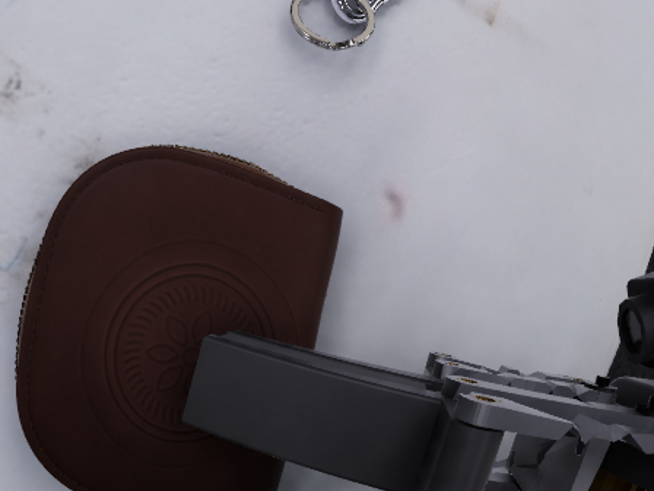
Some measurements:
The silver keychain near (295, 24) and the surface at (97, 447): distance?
Approximately 14.8 cm.
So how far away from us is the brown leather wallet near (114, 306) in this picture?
Approximately 13.2 cm.
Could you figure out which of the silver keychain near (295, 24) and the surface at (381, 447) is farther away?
The silver keychain near (295, 24).
